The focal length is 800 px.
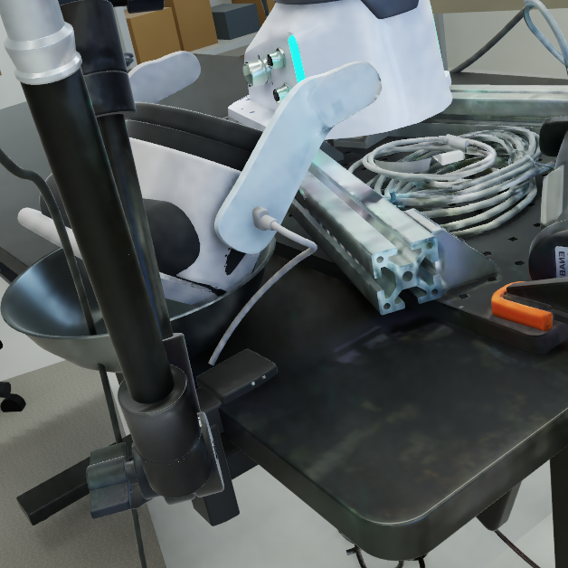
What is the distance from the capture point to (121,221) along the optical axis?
22.8cm

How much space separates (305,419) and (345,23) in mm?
340

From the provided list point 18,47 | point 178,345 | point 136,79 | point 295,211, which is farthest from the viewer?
point 295,211

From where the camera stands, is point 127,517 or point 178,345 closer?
point 178,345

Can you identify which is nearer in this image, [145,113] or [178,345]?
[178,345]

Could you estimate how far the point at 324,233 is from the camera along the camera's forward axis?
550 millimetres

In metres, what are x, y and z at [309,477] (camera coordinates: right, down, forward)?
(0.012, 0.089, 0.370)

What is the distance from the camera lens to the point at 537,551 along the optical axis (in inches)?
51.33

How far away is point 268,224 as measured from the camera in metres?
0.412

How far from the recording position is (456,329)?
46.1 centimetres

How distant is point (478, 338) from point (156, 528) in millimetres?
1193

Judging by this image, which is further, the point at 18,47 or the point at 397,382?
the point at 397,382

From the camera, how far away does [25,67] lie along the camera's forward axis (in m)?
0.193

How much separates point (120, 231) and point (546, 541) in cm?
126.6

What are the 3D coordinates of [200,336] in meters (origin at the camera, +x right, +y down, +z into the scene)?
(-0.048, 0.030, 0.460)

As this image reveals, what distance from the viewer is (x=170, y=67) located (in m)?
0.586

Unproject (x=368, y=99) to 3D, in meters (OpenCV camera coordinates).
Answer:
(0.047, -0.103, 0.446)

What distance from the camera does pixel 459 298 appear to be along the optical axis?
18.47 inches

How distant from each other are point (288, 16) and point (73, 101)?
0.478 meters

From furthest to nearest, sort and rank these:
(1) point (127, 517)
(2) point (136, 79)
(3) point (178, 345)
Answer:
1. (1) point (127, 517)
2. (2) point (136, 79)
3. (3) point (178, 345)

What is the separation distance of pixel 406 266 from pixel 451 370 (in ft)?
0.222

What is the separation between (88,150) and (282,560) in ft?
4.192

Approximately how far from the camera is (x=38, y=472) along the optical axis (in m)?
1.720
